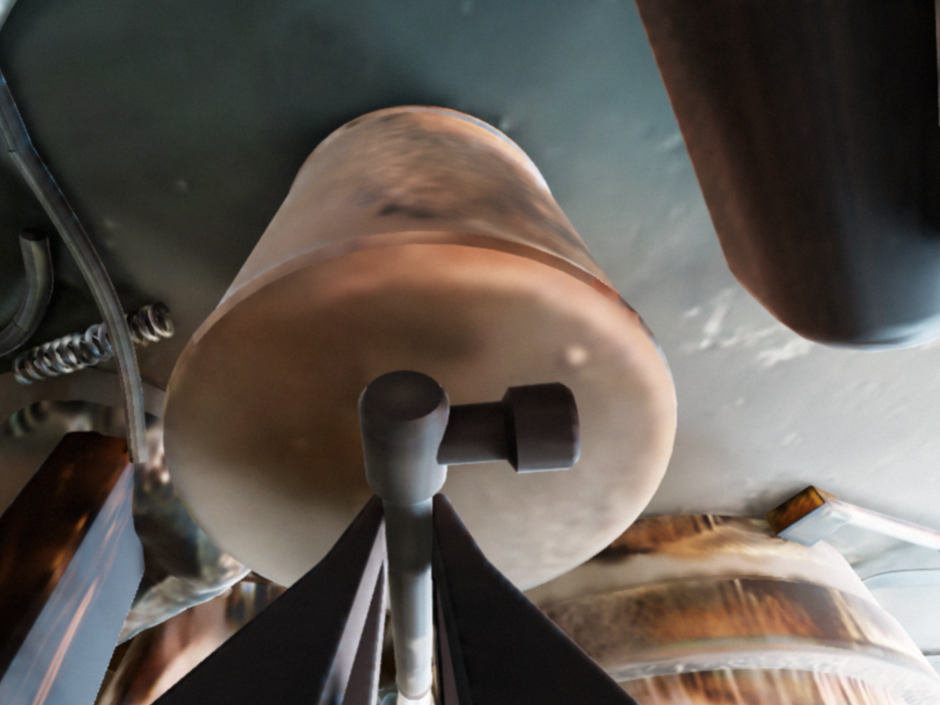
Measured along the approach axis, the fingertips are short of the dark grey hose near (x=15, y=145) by 11.4 centimeters.
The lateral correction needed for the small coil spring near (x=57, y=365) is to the left.
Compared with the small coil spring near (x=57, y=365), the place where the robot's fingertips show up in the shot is lower.
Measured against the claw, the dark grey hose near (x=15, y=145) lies left.
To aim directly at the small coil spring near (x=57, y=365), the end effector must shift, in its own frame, down.
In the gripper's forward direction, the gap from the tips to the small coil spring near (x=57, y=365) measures 12.5 centimeters.
